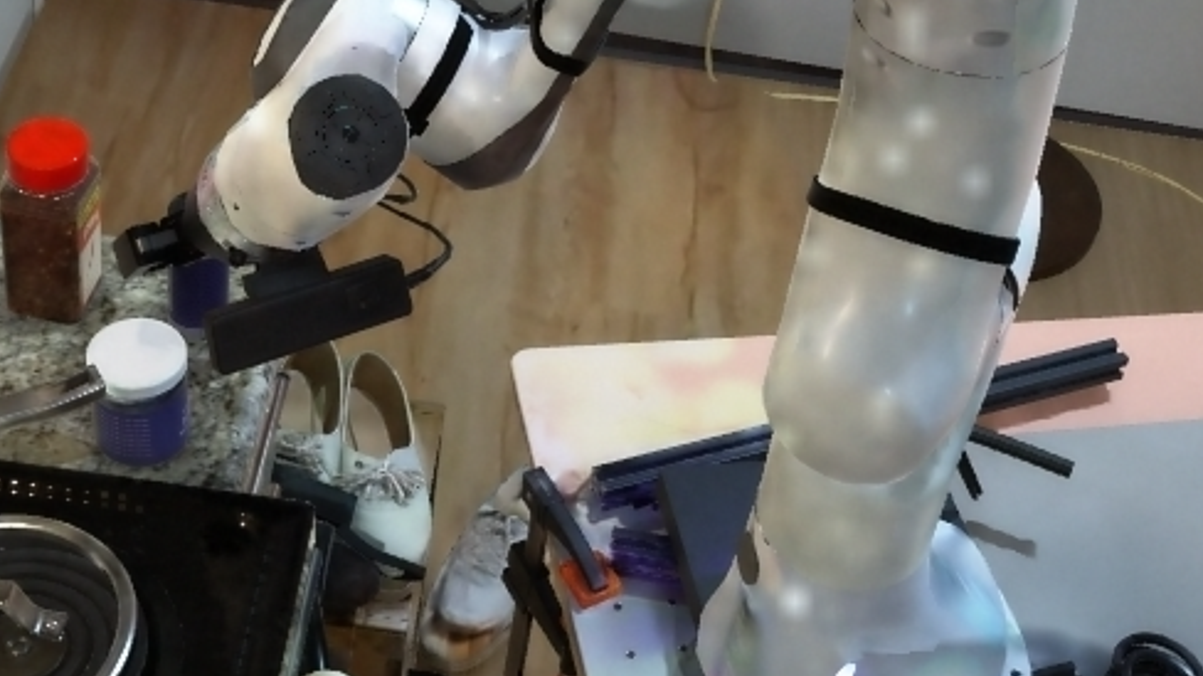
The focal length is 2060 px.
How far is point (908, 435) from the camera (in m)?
1.066
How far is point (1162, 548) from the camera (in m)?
1.540
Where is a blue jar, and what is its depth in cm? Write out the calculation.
Pixel: (159, 440)
Endpoints: (95, 439), (189, 412)
Size in the image = sqrt((189 - 95)**2 + (439 - 412)**2) = 98 px
Actual size ~ 6.6 cm
Depth = focal length * actual size / size in the image = 2060 * 6.6 / 98 = 138.7 cm
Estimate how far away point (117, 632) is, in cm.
120.4
